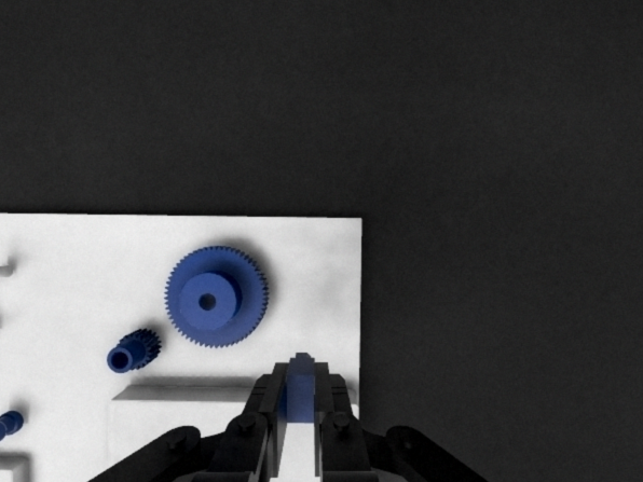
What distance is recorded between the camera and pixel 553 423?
0.169 m

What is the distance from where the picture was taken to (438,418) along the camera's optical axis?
0.167m

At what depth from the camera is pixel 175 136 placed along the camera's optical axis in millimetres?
163

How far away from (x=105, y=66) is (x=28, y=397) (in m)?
0.225

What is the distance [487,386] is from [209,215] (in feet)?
0.719

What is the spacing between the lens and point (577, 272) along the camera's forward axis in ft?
0.555

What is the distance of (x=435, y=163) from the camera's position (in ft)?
0.549

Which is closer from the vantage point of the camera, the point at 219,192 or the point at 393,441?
the point at 393,441

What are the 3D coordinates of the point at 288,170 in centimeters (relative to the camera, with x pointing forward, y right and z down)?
(16.5, -2.3, -4.7)

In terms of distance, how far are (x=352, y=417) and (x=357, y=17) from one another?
0.223 meters

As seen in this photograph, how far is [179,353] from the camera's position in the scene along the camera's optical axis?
15.7 cm

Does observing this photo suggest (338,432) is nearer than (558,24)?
Yes

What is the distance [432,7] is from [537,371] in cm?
25.3

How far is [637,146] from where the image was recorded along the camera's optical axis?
17.1cm

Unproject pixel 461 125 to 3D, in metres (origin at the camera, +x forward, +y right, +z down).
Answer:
(0.168, 0.092, -0.077)

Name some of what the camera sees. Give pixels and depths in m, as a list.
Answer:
- small blue cylindrical connector (4, 427): 0.145 m
- large blue gear (207, 277): 0.137 m
- small blue gear (139, 355): 0.141 m

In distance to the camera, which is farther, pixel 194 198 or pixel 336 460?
pixel 194 198

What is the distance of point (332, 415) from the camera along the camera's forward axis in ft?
0.256
